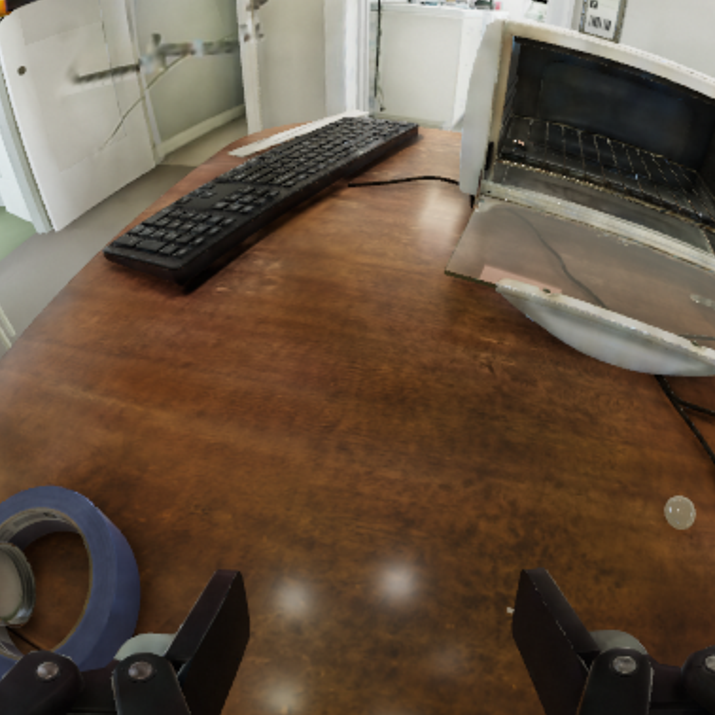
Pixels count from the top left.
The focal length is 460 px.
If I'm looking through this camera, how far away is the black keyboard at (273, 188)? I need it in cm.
44.8 cm
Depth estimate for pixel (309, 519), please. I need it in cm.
22.2 cm
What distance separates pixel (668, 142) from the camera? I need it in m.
0.459 m
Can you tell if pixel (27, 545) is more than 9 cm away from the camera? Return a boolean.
true
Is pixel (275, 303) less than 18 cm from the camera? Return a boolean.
false
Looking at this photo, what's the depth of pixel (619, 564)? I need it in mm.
196 mm
